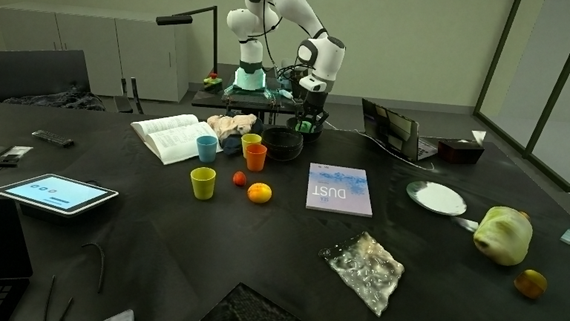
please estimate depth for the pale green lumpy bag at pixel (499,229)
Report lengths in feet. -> About 3.3 ft
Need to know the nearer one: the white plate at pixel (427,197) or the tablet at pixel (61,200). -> The tablet
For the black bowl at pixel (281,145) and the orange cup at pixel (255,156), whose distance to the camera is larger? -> The black bowl
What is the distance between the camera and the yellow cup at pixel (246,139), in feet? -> About 4.7 ft
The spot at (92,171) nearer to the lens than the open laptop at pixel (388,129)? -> Yes
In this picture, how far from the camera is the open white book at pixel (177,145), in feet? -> About 4.5 ft
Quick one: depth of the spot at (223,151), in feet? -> About 4.8 ft
